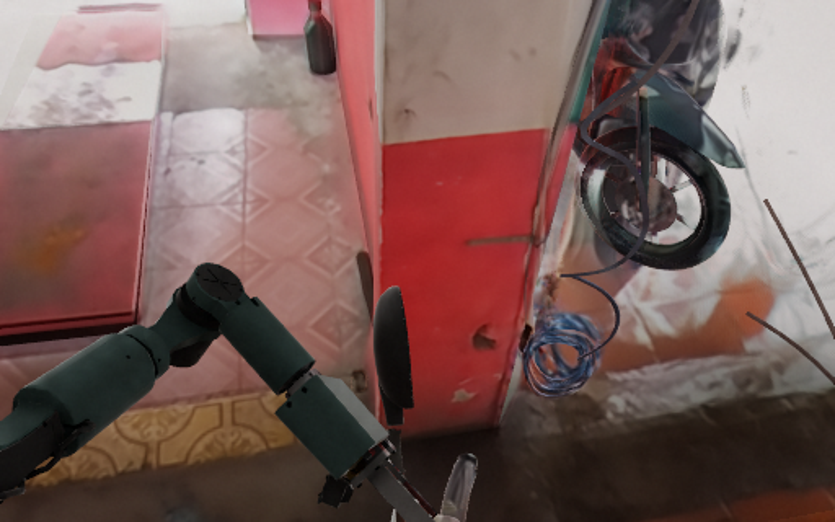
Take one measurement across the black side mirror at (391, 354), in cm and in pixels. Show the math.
Actual span ≈ 15.5 cm
Endpoints: (385, 290), (399, 425)
Span in the image = sqrt((399 - 385)^2 + (425 - 290)^2) = 136 px
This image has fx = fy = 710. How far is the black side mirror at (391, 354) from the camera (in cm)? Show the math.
Depth = focal length * actual span / span in the image = 710 * 15.5 / 136 = 80.9 cm
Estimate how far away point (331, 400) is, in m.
0.568
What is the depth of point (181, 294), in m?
0.659
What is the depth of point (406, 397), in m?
0.781
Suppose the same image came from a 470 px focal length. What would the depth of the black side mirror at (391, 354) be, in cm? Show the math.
Depth = focal length * actual span / span in the image = 470 * 15.5 / 136 = 53.6 cm
